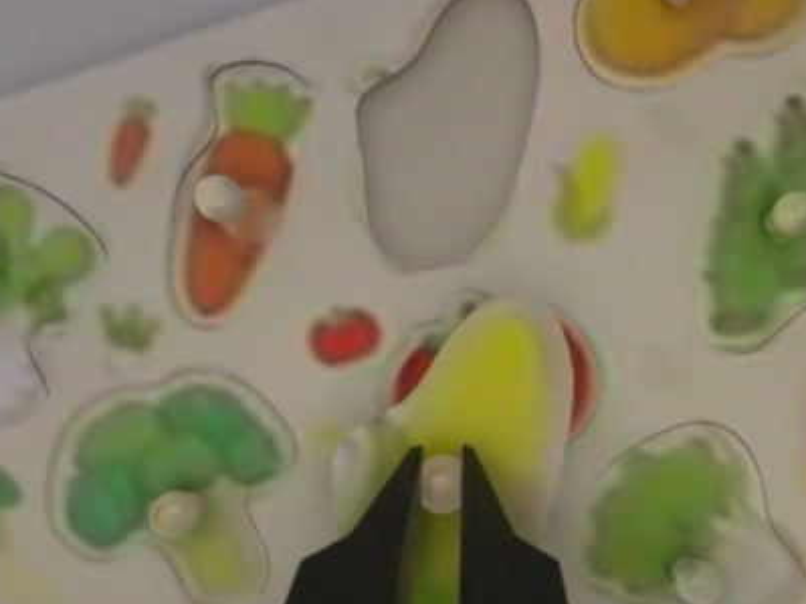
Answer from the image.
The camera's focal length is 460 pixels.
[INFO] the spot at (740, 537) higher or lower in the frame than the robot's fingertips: Lower.
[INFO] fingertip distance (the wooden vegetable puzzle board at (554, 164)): 8.6 centimetres.
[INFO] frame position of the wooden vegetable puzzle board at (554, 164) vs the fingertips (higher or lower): Higher.
